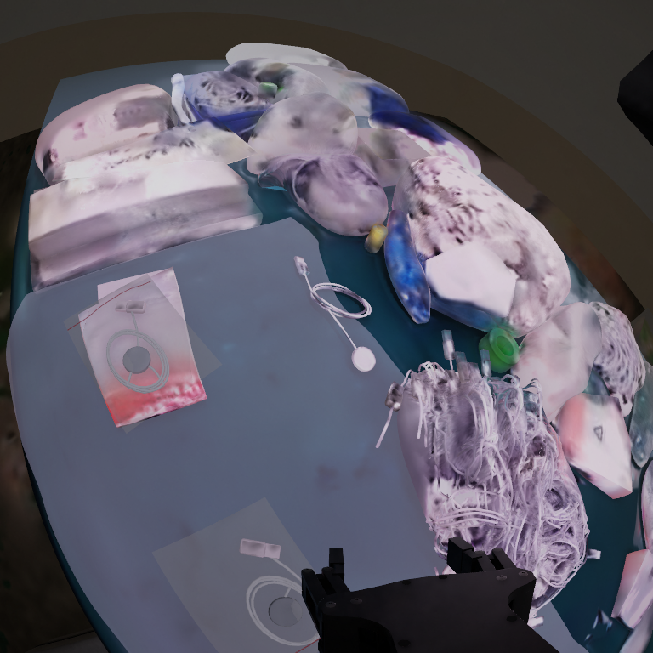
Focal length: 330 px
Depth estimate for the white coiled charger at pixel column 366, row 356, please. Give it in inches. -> 14.1 inches
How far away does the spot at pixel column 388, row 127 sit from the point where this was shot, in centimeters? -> 81.1 centimeters
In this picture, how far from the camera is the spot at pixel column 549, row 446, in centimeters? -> 28.4 centimeters
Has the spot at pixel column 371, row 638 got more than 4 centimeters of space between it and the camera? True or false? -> true
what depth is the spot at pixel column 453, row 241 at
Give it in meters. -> 0.419 meters
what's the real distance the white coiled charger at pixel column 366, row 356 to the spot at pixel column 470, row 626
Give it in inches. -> 11.8 inches
